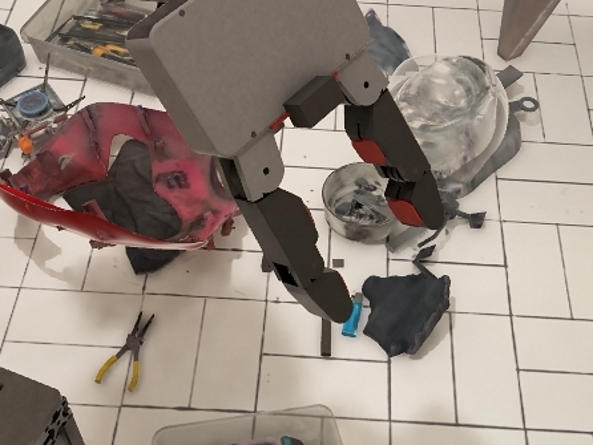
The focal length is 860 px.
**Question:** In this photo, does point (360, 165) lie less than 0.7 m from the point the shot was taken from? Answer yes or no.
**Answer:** No.

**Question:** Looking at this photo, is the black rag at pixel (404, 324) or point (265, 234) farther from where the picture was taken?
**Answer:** black rag at pixel (404, 324)

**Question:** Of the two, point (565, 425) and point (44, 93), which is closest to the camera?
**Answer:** point (565, 425)

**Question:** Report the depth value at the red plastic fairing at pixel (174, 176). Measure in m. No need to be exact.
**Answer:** 1.5

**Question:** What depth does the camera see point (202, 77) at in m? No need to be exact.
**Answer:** 0.6

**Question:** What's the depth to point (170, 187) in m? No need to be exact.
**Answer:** 1.5

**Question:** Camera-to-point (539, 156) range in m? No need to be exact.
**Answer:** 1.6

